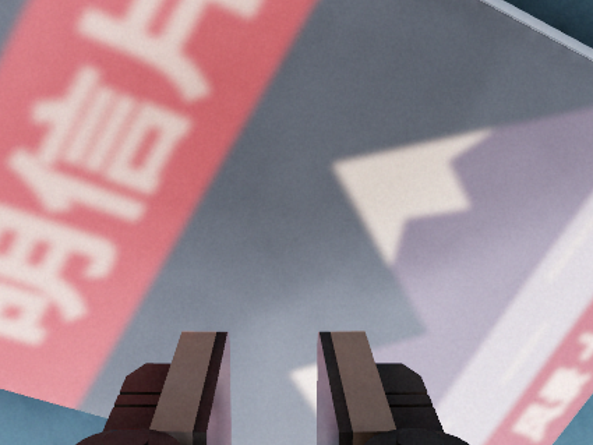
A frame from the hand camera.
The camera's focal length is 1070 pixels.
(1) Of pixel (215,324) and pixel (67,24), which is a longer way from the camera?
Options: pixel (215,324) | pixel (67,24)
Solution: pixel (215,324)
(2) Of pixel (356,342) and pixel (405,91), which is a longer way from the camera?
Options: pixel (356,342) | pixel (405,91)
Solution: pixel (405,91)
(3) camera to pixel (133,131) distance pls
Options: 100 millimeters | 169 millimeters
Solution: 169 millimeters
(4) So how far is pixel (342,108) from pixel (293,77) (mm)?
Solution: 10 millimeters.
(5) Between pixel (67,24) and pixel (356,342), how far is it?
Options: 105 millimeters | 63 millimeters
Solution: 63 millimeters
